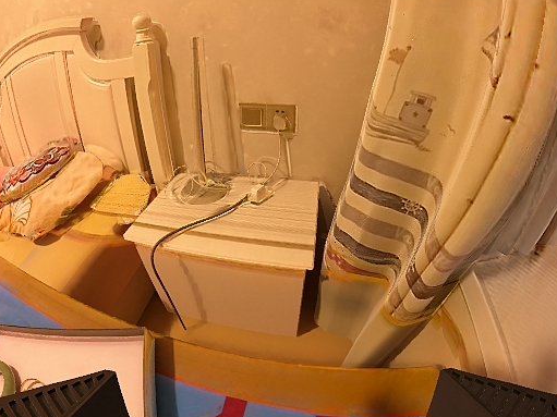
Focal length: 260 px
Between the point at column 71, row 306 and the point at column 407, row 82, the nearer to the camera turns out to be the point at column 71, row 306.
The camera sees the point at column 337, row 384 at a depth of 22.8 centimeters.
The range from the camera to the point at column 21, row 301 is 26.2 centimeters.
